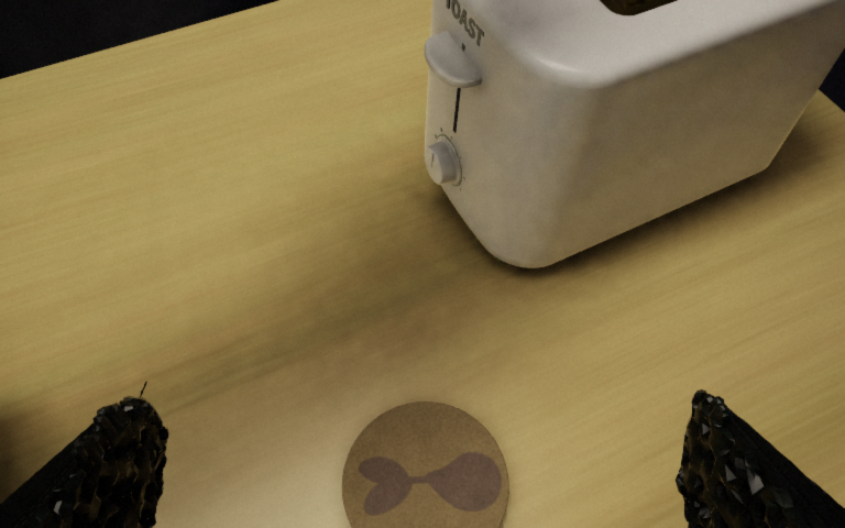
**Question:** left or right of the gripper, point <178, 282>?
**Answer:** left

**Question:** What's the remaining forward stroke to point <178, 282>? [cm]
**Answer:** 24.7 centimeters

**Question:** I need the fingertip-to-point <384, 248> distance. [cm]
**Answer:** 33.1 centimeters

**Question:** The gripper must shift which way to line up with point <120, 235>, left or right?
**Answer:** left

